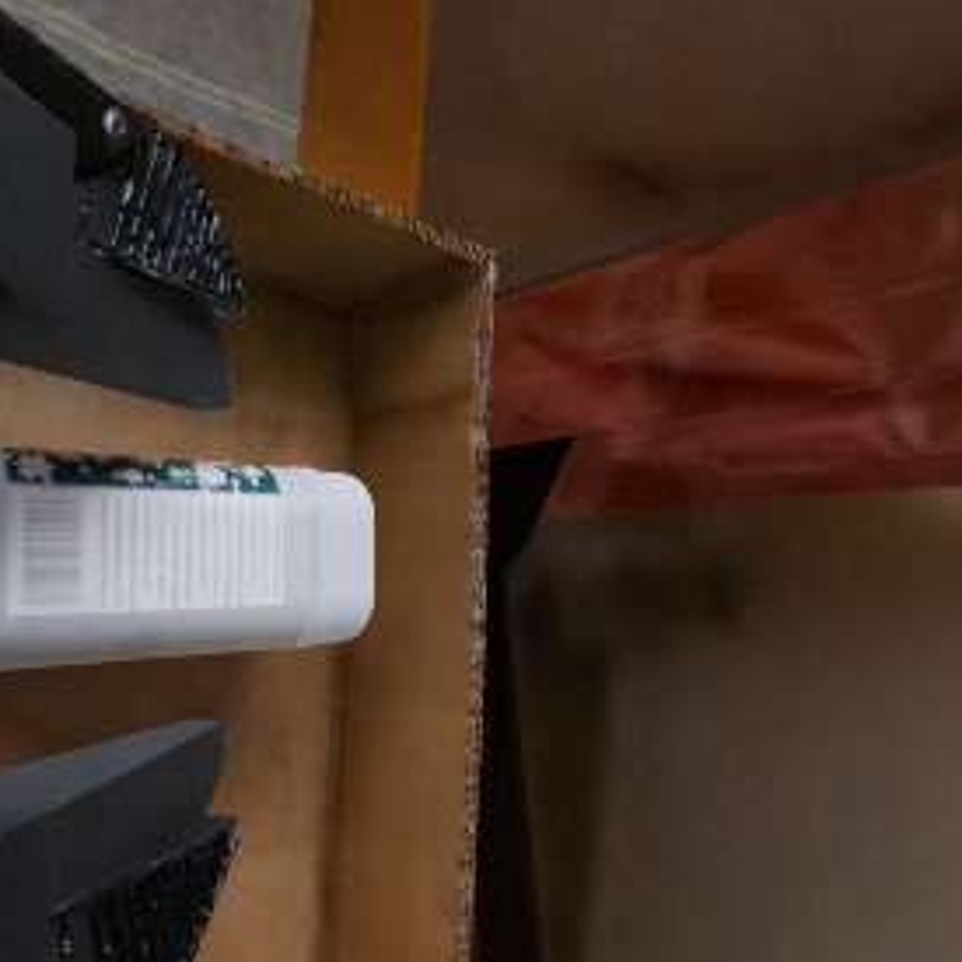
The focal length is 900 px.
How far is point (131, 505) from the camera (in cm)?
17.1
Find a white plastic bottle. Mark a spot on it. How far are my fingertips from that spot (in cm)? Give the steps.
Where the fingertips would meet: at (231, 563), depth ≈ 19.4 cm
White plastic bottle: at (211, 550), depth ≈ 18.1 cm
Forward = object depth − fingertip depth = 18.1 − 19.4 = -1.3 cm
Right of the fingertips ≈ 0.0 cm
Down from the fingertips ≈ -0.3 cm
Distance = √(forward² + right² + down²) = √((-1.3)² + 0.0² + (-0.3)²) = 1.3 cm
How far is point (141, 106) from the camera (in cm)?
17.7
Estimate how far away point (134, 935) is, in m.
0.134
